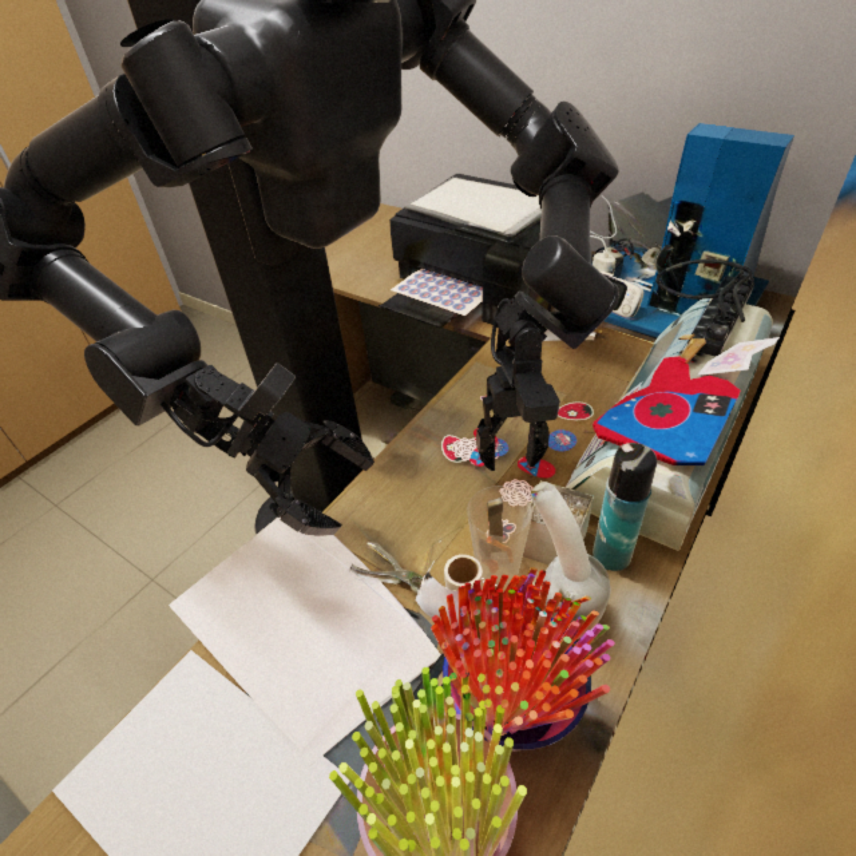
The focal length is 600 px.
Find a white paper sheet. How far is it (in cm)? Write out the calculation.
Pixel: (331, 646)
Edge pixels: (234, 678), (346, 566)
Apparent span = √((346 − 234)² + (678 − 566)²) = 158 px
Actual span ≈ 21.5 cm
Distance = focal length × actual span ÷ apparent span = 600 × 21.5 ÷ 158 = 81.6 cm
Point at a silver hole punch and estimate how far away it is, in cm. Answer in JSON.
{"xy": [395, 578], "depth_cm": 89.1}
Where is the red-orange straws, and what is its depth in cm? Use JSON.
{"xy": [539, 713], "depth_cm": 58.2}
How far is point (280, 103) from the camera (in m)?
0.726
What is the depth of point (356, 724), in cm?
74.8
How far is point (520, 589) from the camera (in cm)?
68.0
